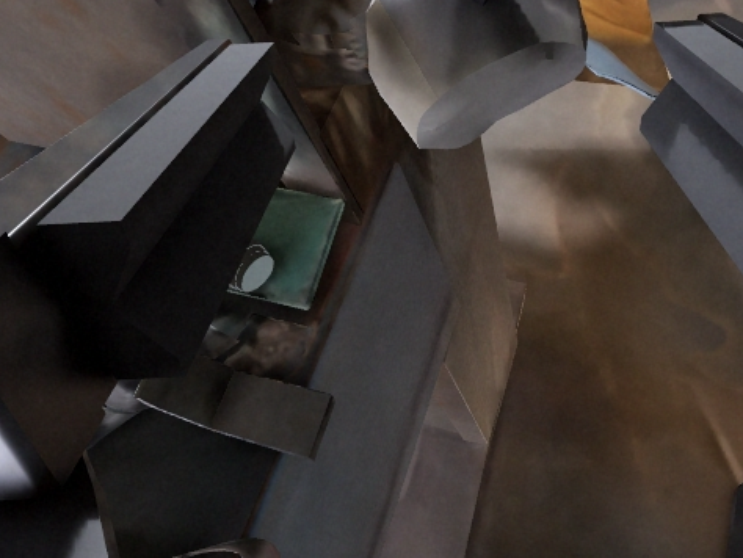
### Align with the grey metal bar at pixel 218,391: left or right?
left

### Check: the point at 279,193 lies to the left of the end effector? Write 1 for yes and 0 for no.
1

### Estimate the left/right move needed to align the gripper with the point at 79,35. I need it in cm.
left by 20.9 cm

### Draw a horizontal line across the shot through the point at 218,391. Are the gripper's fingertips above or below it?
above

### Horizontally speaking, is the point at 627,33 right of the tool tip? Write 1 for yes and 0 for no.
1

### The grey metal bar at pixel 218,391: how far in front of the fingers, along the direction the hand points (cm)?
~14.4 cm

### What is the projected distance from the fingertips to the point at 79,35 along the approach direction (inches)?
~9.6 in

